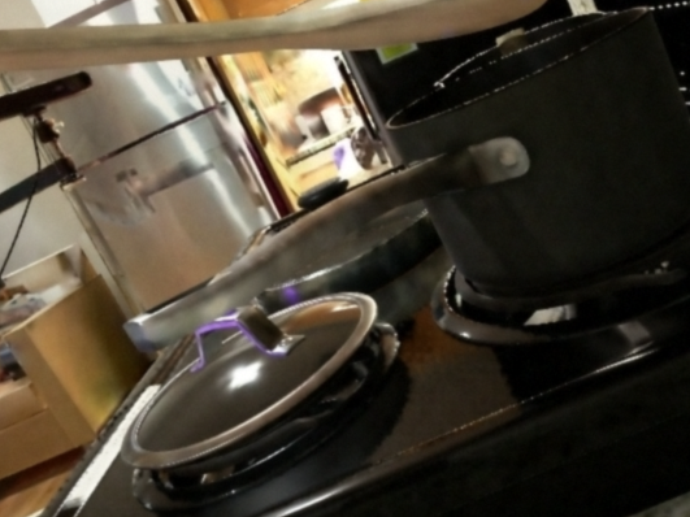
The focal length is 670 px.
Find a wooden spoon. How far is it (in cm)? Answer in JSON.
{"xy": [465, 4], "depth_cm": 24.4}
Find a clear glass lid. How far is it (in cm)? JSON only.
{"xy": [243, 383], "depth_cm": 38.4}
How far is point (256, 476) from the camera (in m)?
0.341
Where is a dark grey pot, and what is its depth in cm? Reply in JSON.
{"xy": [486, 143], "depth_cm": 34.6}
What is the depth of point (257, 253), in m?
0.265
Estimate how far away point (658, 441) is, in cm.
28.3
